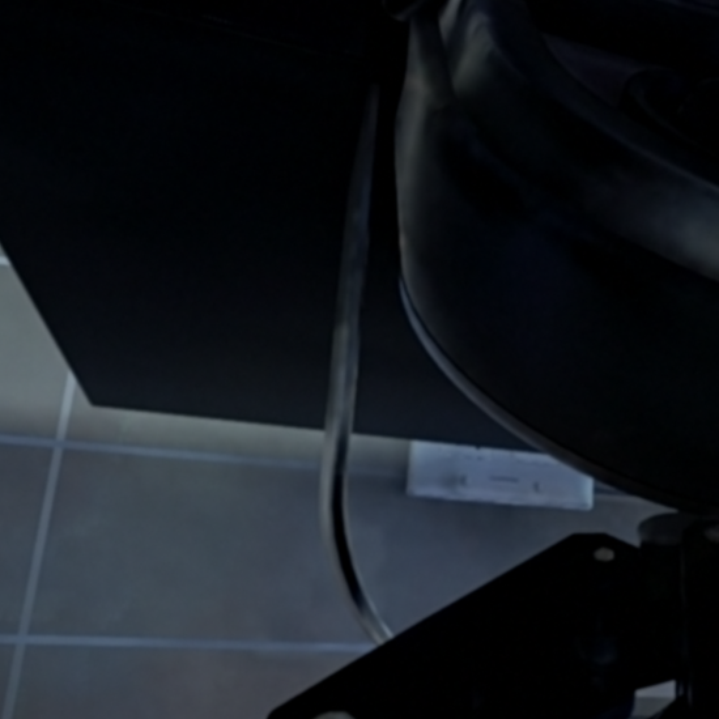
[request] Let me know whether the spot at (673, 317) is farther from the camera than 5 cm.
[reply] Yes
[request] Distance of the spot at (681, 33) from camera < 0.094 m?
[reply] No
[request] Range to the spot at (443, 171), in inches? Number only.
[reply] 4.6
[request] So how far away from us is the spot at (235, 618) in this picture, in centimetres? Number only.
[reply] 45.9
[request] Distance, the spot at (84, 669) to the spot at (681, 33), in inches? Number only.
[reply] 16.3
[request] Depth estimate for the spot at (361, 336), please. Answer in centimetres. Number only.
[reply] 26.4
